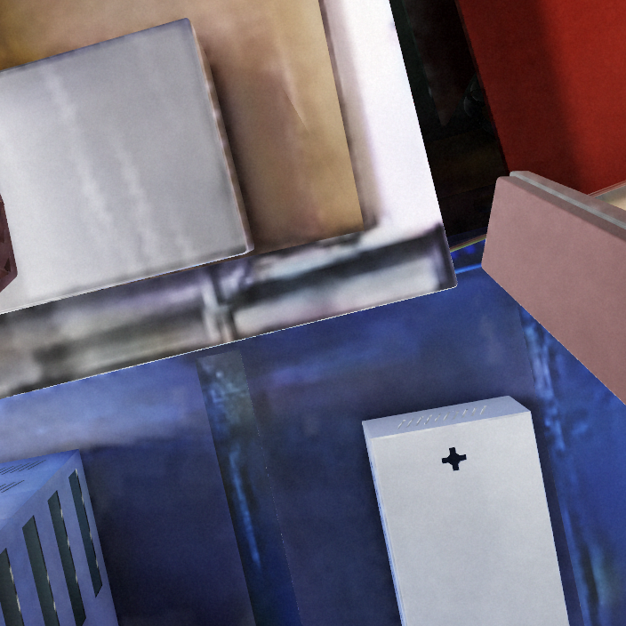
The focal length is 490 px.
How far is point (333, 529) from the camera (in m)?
0.315
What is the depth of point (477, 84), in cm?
63.8
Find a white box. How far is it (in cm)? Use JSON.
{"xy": [453, 557], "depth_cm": 28.3}
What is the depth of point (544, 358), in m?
0.301
